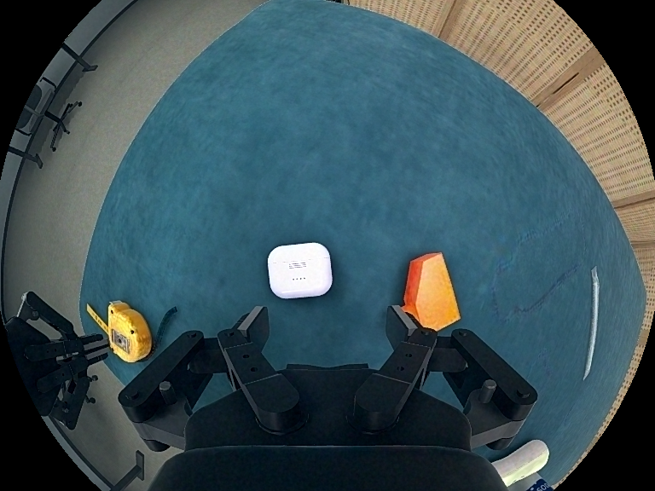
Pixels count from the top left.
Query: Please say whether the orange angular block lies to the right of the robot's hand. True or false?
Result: true
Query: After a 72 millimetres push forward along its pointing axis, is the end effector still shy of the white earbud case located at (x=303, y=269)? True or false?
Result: false
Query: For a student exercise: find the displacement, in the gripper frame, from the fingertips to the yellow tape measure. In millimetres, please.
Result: left by 227 millimetres, down by 41 millimetres, forward by 23 millimetres
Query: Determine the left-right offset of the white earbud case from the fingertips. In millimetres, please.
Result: left by 20 millimetres
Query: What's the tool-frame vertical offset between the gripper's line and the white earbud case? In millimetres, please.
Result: up by 24 millimetres
